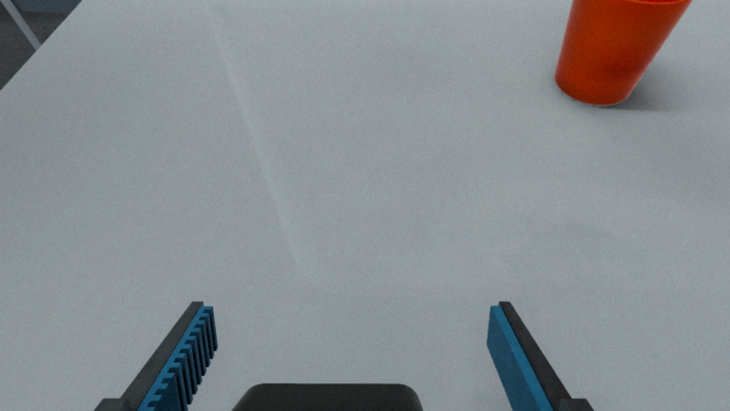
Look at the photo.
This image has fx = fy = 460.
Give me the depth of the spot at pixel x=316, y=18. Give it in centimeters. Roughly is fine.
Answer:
41 cm
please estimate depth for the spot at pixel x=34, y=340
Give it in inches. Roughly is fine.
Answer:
9 in
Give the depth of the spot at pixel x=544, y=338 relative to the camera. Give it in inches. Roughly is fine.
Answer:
9 in
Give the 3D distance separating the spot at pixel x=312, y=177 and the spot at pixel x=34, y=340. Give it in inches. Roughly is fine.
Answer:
6 in
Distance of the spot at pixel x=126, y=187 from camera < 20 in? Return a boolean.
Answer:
True
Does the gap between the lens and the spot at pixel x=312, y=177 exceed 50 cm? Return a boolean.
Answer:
False
